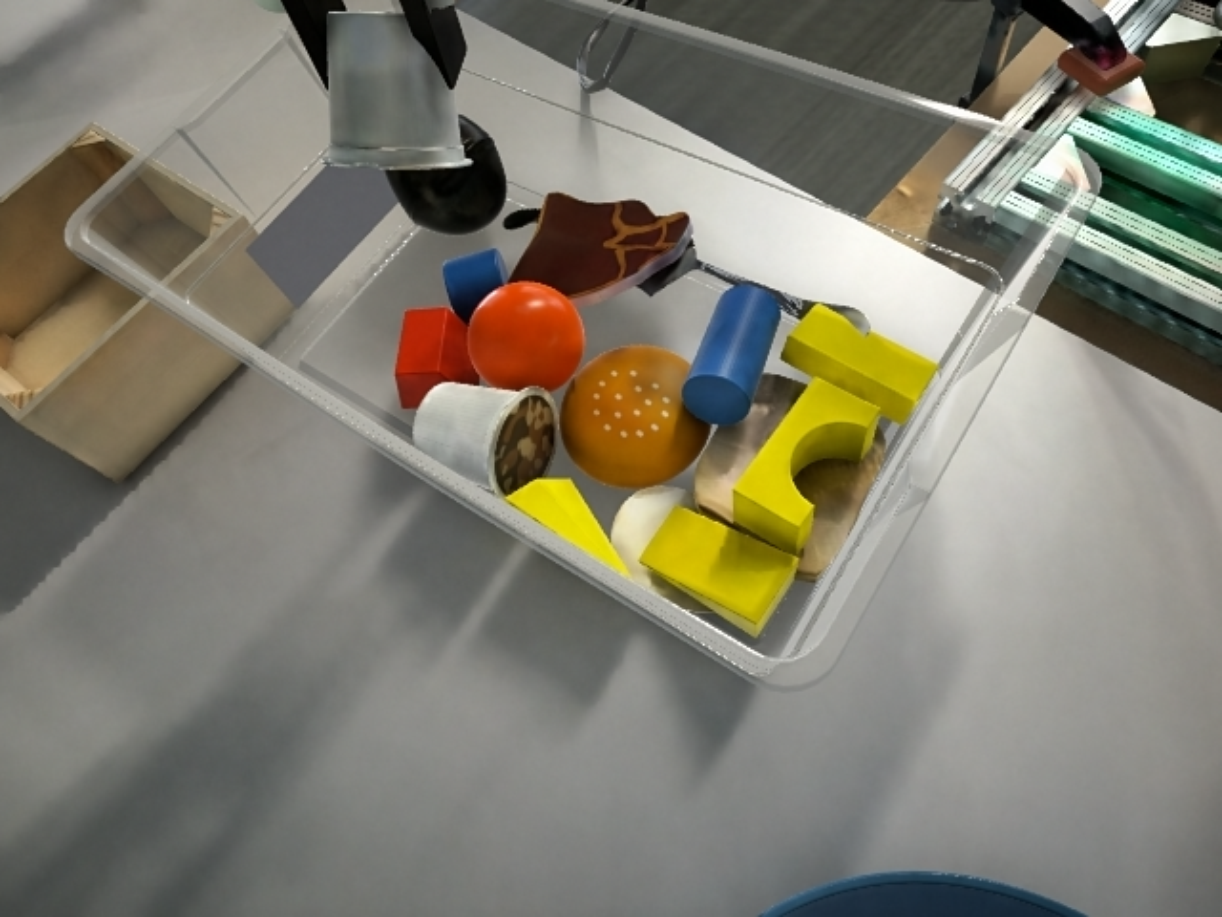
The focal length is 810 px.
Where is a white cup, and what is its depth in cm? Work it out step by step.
Position in the image: (411, 109)
Edges: (328, 90), (453, 90)
Size in the image = 453 - 328 = 125 px
Real size: about 3.9 cm
Depth = focal length * real size / size in the image = 810 * 3.9 / 125 = 25.3 cm
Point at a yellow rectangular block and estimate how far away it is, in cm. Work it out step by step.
Position in the image: (732, 570)
Edges: (696, 599), (739, 533)
Size in the image = sqrt((739 - 696)^2 + (599 - 533)^2) = 79 px
Real size: about 3.0 cm
Depth = focal length * real size / size in the image = 810 * 3.0 / 79 = 30.8 cm
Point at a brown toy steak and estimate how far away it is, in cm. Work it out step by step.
Position in the image: (589, 239)
Edges: (587, 305), (614, 202)
Size in the image = sqrt((614 - 587)^2 + (305 - 202)^2) = 106 px
Real size: about 5.3 cm
Depth = focal length * real size / size in the image = 810 * 5.3 / 106 = 40.5 cm
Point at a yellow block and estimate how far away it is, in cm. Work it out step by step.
Position in the image: (820, 430)
Edges: (756, 534), (851, 394)
Size in the image = sqrt((851 - 756)^2 + (534 - 394)^2) = 169 px
Real size: about 6.4 cm
Depth = focal length * real size / size in the image = 810 * 6.4 / 169 = 30.7 cm
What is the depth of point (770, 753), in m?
0.298
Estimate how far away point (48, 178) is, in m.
0.420
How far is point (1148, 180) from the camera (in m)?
0.497
